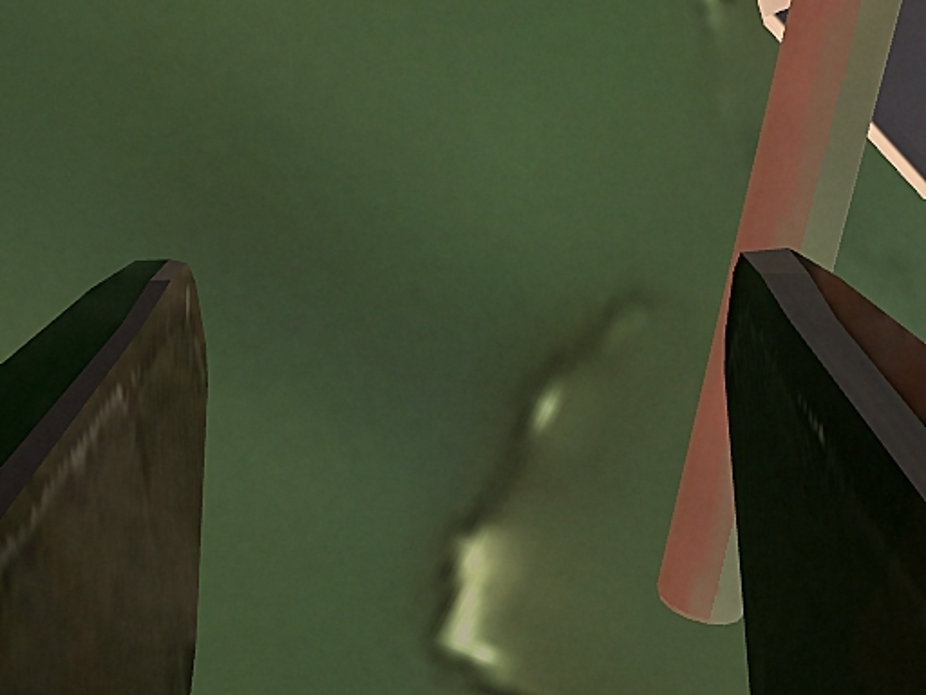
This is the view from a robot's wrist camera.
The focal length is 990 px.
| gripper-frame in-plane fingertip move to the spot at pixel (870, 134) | Right by 11.3cm, down by 3.3cm. |
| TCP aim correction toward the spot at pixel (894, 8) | Right by 5.5cm, up by 2.3cm. |
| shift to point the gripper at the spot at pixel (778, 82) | Right by 4.2cm, up by 1.3cm. |
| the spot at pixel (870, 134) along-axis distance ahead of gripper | 19.7cm. |
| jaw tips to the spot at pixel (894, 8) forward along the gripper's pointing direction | 6.0cm. |
